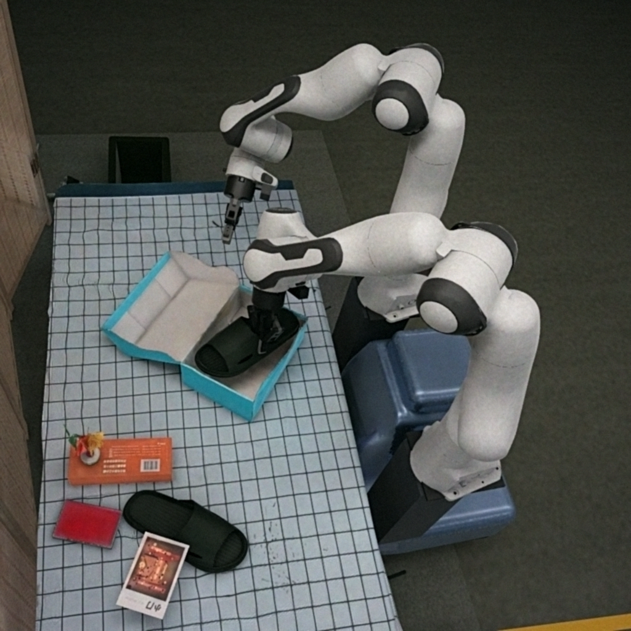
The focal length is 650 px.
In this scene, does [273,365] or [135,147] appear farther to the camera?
[135,147]

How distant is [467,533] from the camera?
2.006 meters

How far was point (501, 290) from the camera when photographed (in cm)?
106.2

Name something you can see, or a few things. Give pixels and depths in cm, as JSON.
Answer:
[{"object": "black slide sandal", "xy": [190, 527], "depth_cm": 131.9}, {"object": "red flat case", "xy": [102, 531], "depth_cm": 133.8}, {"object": "white-edged picture card", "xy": [161, 557], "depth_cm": 125.8}, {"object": "orange box", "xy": [120, 468], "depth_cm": 137.9}]

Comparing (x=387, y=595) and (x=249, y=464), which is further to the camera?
(x=249, y=464)

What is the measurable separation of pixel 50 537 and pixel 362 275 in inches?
32.87

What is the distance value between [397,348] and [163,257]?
65.4cm

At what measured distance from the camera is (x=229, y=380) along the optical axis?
1.588 metres

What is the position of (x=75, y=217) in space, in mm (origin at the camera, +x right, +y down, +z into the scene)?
(-664, -272, 1794)

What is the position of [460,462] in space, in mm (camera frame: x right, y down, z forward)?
(316, 320, 1414)

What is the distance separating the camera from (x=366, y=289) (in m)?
1.762

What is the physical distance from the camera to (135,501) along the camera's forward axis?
4.522 feet

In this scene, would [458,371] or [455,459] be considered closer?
[455,459]

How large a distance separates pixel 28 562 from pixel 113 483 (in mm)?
533

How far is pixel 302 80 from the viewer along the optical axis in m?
1.369

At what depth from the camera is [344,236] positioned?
3.752 feet

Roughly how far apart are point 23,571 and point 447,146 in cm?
142.5

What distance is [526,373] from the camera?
45.00 inches
